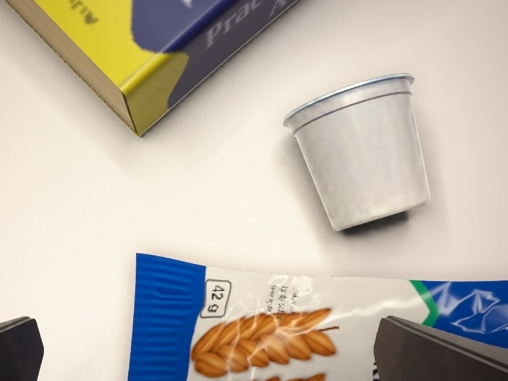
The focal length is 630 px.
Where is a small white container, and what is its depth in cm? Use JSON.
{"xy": [375, 169], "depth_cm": 21.3}
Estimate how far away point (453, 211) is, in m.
0.251
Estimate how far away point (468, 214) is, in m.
0.251
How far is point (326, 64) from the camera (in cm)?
26.6
